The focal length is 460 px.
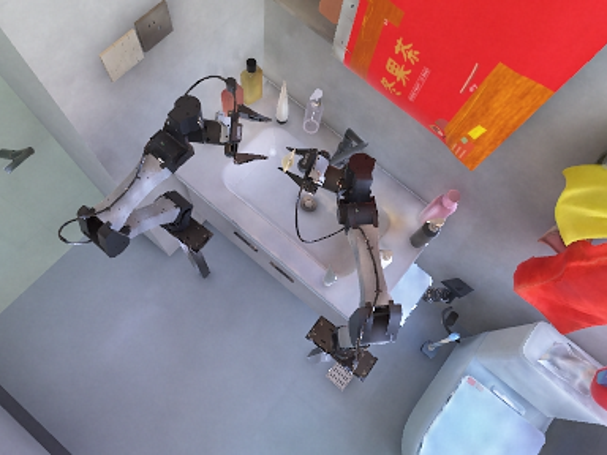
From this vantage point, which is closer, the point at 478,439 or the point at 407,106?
the point at 407,106

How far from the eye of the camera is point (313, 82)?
1.443m

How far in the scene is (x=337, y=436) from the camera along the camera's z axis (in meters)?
1.948

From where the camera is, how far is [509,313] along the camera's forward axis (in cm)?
172.8

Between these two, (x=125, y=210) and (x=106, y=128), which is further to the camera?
(x=106, y=128)

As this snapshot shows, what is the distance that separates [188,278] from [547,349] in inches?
57.43

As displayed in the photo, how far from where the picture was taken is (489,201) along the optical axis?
129.9 cm

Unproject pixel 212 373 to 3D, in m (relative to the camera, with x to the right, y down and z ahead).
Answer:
(-0.390, 0.630, 1.978)

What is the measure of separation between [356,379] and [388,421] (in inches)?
8.51

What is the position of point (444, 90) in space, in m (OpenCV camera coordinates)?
(0.285, -0.275, 0.919)

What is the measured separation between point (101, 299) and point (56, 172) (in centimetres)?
63.7

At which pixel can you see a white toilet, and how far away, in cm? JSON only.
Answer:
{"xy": [517, 378], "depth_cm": 164.5}

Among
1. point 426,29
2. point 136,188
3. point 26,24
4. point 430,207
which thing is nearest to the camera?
point 26,24

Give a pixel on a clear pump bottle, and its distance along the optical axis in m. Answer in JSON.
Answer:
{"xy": [315, 120], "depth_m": 1.487}

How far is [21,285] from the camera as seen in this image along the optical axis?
1956 mm

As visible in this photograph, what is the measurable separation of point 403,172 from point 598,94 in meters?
0.684

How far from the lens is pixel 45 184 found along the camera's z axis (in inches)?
64.58

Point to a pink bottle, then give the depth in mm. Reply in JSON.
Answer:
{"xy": [430, 214], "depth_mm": 1427}

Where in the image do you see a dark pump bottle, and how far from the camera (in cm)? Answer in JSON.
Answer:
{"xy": [421, 240], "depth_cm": 141.2}

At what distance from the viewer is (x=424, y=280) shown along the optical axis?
71.91 inches

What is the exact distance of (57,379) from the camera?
6.276ft
